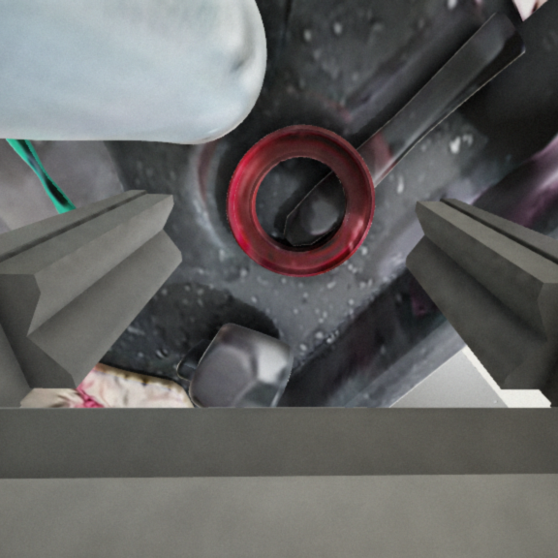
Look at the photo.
I need to point straight at the point at 260,271. How much left/right, how much up/down?
(1) left by 1.6 cm, then up by 2.9 cm
(2) left by 1.6 cm, then down by 2.9 cm
Answer: 2
I need the distance from the fingertips to the red plastic ring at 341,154.
(1) 6.1 cm
(2) 3.1 cm
Answer: 2
how much up/down does the arm need to go, in the gripper's own frame, to face the point at 292,77 straight on
(1) up by 4.5 cm
(2) down by 4.5 cm
Answer: 1
Lateral offset, tool tip to the point at 513,62?
(1) left by 7.9 cm
(2) right by 7.9 cm
Answer: 2
Which direction, up or down in its own view, must the hand go to point right at the point at 513,62?
(1) down
(2) up
Answer: 2
What forward distance along the gripper's pointing direction separates the fingertips from the point at 513,62?
(1) 2.8 cm
(2) 4.5 cm
Answer: 1
How far ahead of the fingertips is the point at 260,271, measured along the gripper's pointing direction?
(1) 2.3 cm
(2) 1.1 cm
(3) 0.3 cm
(4) 0.6 cm
Answer: 1
